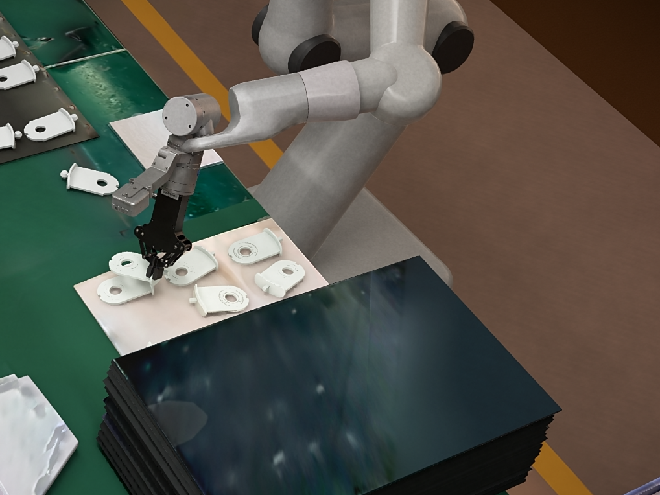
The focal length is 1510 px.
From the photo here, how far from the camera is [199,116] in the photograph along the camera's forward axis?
2222 mm

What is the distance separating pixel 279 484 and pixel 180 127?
58.4 cm

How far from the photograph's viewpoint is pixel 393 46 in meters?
2.328

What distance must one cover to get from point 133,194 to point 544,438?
2.248ft

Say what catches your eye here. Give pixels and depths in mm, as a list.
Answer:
- white plastic component [81,176]: 2569 mm

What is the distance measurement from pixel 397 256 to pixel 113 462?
1255 mm

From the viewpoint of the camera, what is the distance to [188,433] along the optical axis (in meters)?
1.979

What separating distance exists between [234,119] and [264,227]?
1.040ft

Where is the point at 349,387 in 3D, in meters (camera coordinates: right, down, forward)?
(0.027, 0.193, 2.081)

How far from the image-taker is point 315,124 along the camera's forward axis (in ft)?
9.951

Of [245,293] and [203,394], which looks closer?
[203,394]

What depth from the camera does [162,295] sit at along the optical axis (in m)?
2.390

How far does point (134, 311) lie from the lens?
92.72 inches

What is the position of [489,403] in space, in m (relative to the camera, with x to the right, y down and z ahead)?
(0.222, 0.217, 2.095)

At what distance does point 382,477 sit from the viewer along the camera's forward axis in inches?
77.50

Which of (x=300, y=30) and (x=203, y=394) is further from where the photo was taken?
(x=300, y=30)

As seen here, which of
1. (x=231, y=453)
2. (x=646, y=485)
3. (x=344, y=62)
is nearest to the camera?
(x=231, y=453)

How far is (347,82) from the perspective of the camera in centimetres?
228.0
